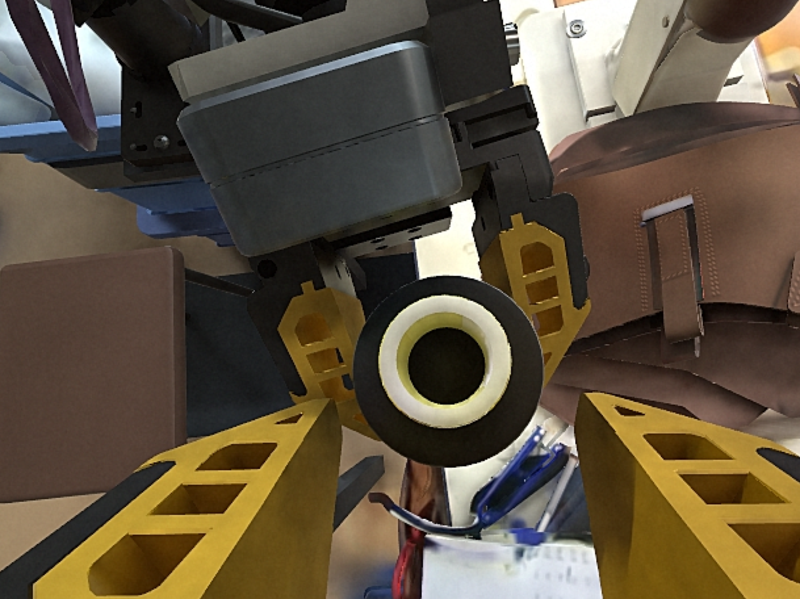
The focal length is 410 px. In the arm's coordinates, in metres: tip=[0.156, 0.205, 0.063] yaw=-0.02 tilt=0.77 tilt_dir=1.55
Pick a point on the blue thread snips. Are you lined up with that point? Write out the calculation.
Blue thread snips: pixel (512, 477)
Going straight down, the gripper lands at: (454, 401)
Offset right in the image ≈ 0.041 m
Offset up in the image ≈ -0.056 m
Image right, in the arm's axes = (cos(yaw), sin(yaw)) = (cos(-0.02), sin(-0.02)) = (1.000, -0.020)
Image up, in the arm's axes = (-sin(yaw), cos(yaw)) = (0.020, 1.000)
Move = offset right × image right + offset up × image up = 0.041 × (1.000, -0.020) + (-0.056) × (0.020, 1.000) = (0.040, -0.057) m
New position = tip + move = (0.156, 0.205) + (0.040, -0.057) = (0.196, 0.148) m
Distance to move = √(0.040² + (-0.057)²) = 0.070 m
Lined up (within 0.02 m)? 0.070 ≥ 0.02, so no
